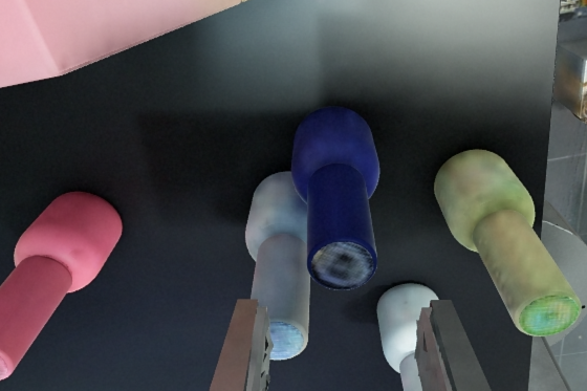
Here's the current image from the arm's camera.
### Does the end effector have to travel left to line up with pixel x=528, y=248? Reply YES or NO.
NO

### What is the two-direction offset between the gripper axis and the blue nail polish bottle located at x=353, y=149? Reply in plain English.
To center the blue nail polish bottle located at x=353, y=149 on the tool axis, the gripper moves 0.6 centimetres to the right and 1.2 centimetres up.

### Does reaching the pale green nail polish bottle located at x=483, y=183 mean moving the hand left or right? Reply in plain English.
To reach the pale green nail polish bottle located at x=483, y=183, the hand has to go right.

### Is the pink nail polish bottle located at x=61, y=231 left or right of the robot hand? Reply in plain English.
The pink nail polish bottle located at x=61, y=231 lies to the gripper's left.

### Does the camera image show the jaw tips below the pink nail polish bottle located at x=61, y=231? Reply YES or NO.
YES.

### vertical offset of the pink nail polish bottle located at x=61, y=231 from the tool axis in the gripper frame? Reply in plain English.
The TCP, moving up or down in the gripper's own frame to center on the pink nail polish bottle located at x=61, y=231, needs to go 2.4 centimetres down.

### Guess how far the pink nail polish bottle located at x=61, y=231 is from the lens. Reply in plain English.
In this image, the depth of the pink nail polish bottle located at x=61, y=231 is roughly 16.8 centimetres.

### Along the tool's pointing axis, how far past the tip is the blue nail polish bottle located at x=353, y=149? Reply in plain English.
The blue nail polish bottle located at x=353, y=149 lies ahead of the gripper tips, along the gripper axis, by 6.3 centimetres.

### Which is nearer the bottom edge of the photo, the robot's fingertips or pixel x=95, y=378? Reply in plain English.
Pixel x=95, y=378 is nearer the bottom of the photo than the robot's fingertips.

